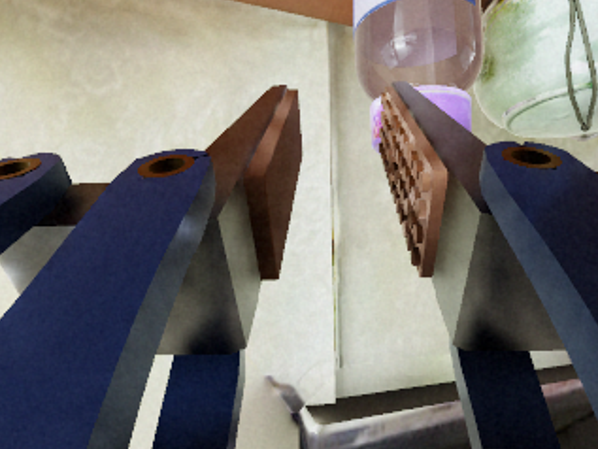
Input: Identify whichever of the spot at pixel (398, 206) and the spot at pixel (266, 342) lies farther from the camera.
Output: spot at pixel (266, 342)
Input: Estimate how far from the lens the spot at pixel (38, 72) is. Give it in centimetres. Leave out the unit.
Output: 24.6
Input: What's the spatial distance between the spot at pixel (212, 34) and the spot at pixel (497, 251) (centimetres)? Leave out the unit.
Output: 29.6
